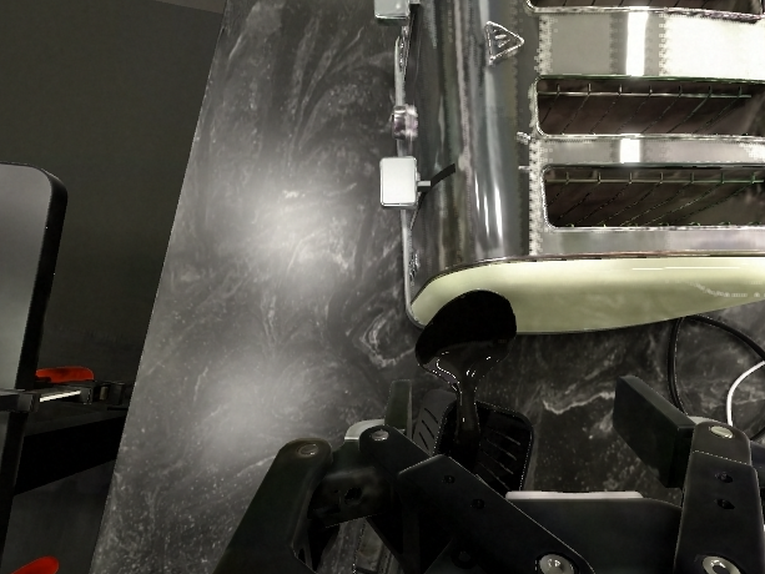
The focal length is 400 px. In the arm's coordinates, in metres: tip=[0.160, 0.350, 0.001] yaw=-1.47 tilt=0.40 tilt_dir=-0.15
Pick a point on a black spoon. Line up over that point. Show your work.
Black spoon: pixel (477, 322)
Spot straight below the gripper: (465, 379)
Gap right in the image ≈ 0.002 m
Gap up in the image ≈ 0.033 m
Image right, in the arm's axes = (cos(yaw), sin(yaw)) = (cos(-1.47), sin(-1.47)) = (0.101, -0.995)
Image up, in the arm's axes = (-sin(yaw), cos(yaw)) = (0.995, 0.101)
Move = gap right × image right + gap up × image up = 0.002 × (0.101, -0.995) + 0.033 × (0.995, 0.101) = (0.033, 0.001) m
Goal = tip + move = (0.160, 0.350) + (0.033, 0.001) = (0.193, 0.351) m
Distance to move = √(0.033² + 0.001²) = 0.033 m
Already lined up (within 0.02 m)? 0.033 ≥ 0.02, so no
